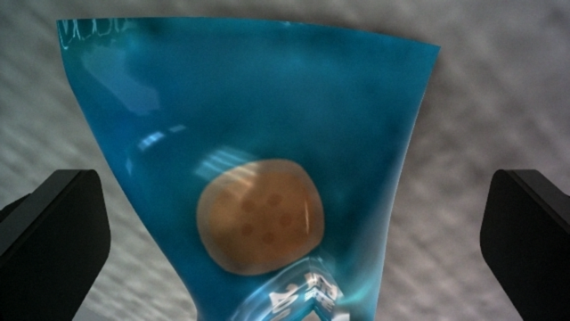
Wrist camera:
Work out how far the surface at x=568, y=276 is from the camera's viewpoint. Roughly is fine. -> 7 cm
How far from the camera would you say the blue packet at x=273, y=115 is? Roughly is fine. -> 8 cm
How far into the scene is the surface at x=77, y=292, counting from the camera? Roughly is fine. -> 9 cm
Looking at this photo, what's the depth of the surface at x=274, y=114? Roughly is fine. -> 8 cm
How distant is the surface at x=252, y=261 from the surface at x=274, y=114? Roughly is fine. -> 3 cm
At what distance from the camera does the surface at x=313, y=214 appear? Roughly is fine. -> 8 cm
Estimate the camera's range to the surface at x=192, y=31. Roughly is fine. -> 8 cm
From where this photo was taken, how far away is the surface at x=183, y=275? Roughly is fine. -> 9 cm
